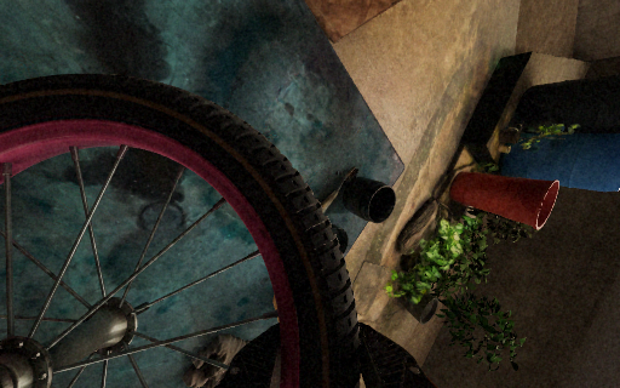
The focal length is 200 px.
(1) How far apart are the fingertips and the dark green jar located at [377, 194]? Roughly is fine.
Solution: 35 centimeters.
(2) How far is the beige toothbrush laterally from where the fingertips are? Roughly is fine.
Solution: 3 centimeters right.
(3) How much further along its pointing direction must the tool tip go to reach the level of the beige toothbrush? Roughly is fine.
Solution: 26 centimeters.
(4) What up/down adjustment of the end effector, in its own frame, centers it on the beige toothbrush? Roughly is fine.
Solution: 11 centimeters up.
